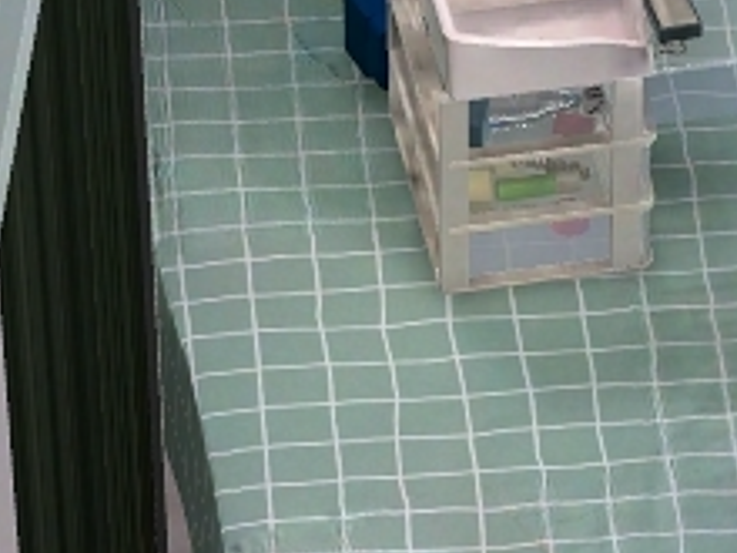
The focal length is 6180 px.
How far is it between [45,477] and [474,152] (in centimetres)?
128.5

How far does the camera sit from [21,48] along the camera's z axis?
116.38 inches

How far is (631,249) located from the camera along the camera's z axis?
4.521 metres

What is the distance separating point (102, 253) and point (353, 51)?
130.4 cm

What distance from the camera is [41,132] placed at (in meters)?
3.119

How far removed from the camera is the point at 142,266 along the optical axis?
3.639 m

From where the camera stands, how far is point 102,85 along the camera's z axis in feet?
11.113

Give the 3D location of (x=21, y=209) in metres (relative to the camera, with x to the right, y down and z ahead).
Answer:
(-0.171, -0.033, 3.043)

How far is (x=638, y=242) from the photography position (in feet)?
14.821

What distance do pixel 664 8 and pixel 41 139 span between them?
1467 millimetres

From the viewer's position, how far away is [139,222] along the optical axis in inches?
142.10

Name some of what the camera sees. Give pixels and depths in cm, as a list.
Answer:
- small box [678, 21]: 452.0 cm

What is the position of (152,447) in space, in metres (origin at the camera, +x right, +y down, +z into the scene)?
(-0.131, 0.103, 3.743)

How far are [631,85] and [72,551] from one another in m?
1.177

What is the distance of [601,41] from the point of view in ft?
14.378
